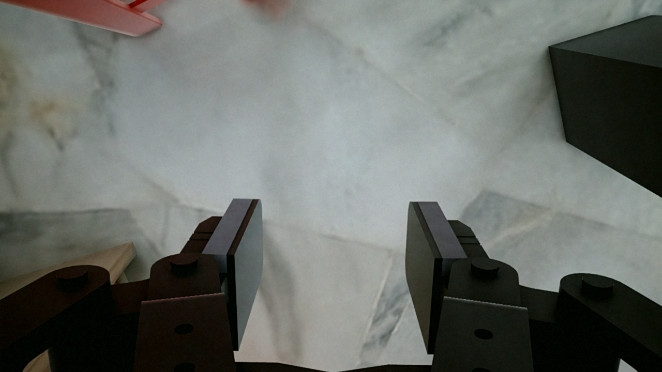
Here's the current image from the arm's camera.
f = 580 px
<question>farther from camera: the point at column 145, row 292 than the point at column 21, row 368? Answer yes or no.</question>
<answer>yes</answer>
<question>If I'm looking through this camera, how far away is the point at column 506, row 303, in millimetres? Tell me briefly.</question>
<answer>Approximately 95 millimeters.</answer>
<question>Pick the nearer of the point at column 166, row 307 and the point at column 133, row 29. Tell me briefly.</question>
<answer>The nearer one is the point at column 166, row 307.</answer>
<question>Length of the straight line joining the point at column 471, row 332 and the point at column 21, row 368, in millimetres? Tell me briefly.</question>
<answer>~65 millimeters</answer>
<question>The point at column 145, row 292 to the point at column 166, row 307, how far, in millimetres? Tell me briefly.</question>
<answer>~27 millimeters</answer>
<question>Estimate depth: the point at column 471, row 332. Give it in millimetres. Tell me briefly.</question>
<answer>The point at column 471, row 332 sits about 78 millimeters away.</answer>
<question>How far away from the viewer does the point at column 589, row 343 sit, in millimetres? Tell me briefly.</question>
<answer>It's roughly 98 millimeters from the lens.</answer>
<question>How far is it from the point at column 133, row 29 over to the point at column 589, row 343, in millimetres? Tell me briefly.</question>
<answer>Looks like 736 millimeters.</answer>
